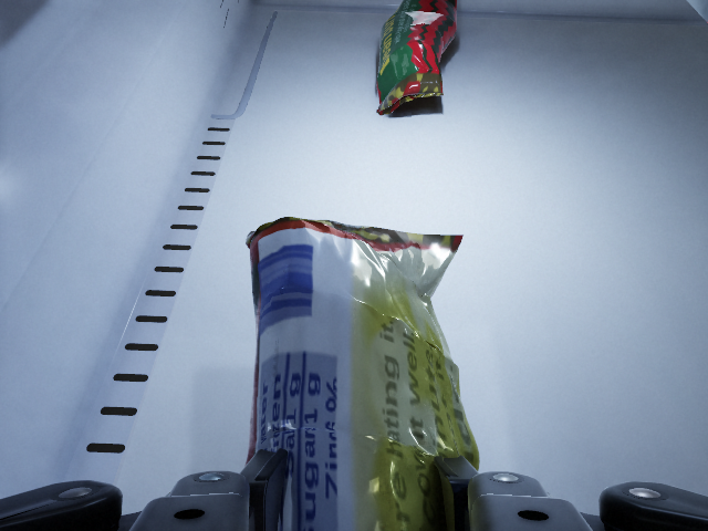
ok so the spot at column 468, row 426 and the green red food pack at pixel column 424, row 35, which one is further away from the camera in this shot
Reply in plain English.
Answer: The green red food pack at pixel column 424, row 35 is deeper.
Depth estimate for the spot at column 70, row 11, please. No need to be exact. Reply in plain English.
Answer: 23 centimeters from the camera.
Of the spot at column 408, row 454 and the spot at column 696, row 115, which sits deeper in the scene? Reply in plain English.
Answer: Farther: the spot at column 696, row 115
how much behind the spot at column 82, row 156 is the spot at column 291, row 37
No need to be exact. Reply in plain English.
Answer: It's 24 centimeters deeper.
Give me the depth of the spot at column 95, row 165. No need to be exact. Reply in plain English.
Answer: About 22 centimeters.
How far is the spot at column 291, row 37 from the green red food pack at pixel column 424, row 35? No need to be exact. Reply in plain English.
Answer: approx 15 centimeters
